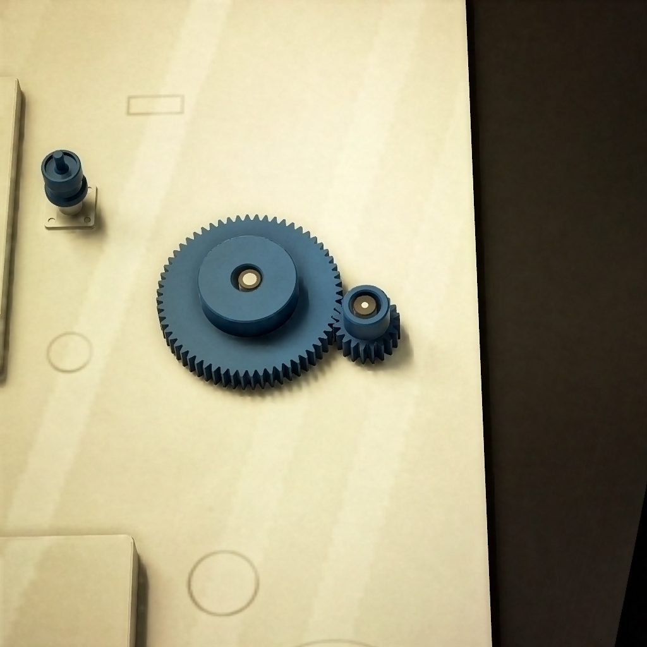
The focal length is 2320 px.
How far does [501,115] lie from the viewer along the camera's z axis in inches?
32.58

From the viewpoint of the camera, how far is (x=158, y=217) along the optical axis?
804mm

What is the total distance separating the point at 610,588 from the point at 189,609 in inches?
5.27

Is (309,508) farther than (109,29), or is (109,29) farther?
(109,29)

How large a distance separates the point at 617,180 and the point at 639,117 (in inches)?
1.11

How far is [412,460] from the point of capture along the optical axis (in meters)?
0.755

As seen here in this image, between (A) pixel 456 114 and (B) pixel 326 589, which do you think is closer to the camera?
(B) pixel 326 589

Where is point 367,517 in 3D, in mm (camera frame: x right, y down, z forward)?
(14, 62, 746)

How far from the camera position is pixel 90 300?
0.789m

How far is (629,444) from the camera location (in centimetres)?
76.3

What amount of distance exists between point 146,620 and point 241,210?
154mm

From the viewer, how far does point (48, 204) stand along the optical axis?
806mm

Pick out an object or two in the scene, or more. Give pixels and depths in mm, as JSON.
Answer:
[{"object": "small blue gear", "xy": [378, 328], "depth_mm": 761}]

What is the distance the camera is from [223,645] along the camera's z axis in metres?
0.726

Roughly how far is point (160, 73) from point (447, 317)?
14.4 centimetres

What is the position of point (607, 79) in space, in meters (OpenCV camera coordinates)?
(0.102, -0.088, 0.833)

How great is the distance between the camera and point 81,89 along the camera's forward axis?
0.832 m

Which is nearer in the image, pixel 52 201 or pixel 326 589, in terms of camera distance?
pixel 326 589
